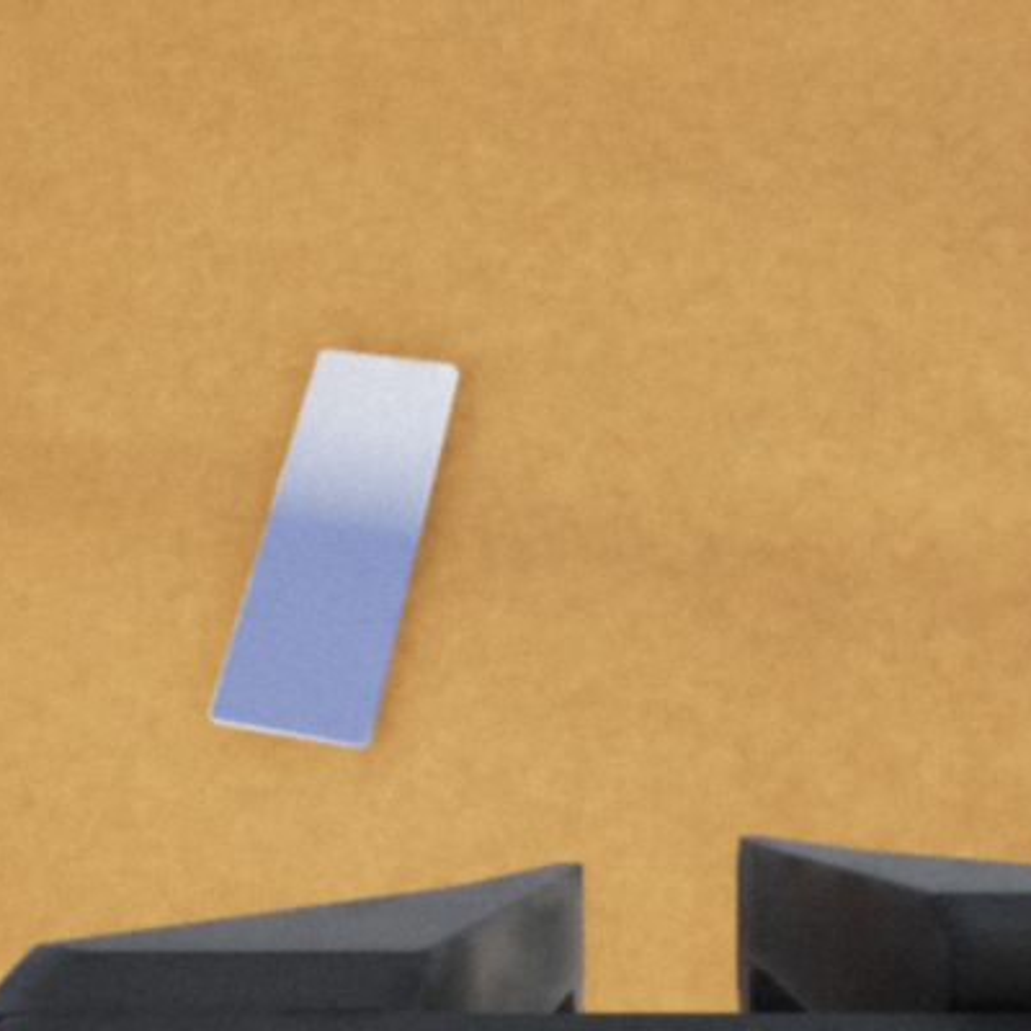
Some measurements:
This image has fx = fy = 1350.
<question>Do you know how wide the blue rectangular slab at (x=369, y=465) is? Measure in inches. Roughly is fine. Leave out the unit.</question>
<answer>1</answer>
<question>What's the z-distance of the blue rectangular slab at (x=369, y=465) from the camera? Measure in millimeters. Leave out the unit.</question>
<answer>197</answer>
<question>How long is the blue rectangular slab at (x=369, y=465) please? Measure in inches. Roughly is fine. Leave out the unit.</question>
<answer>2</answer>
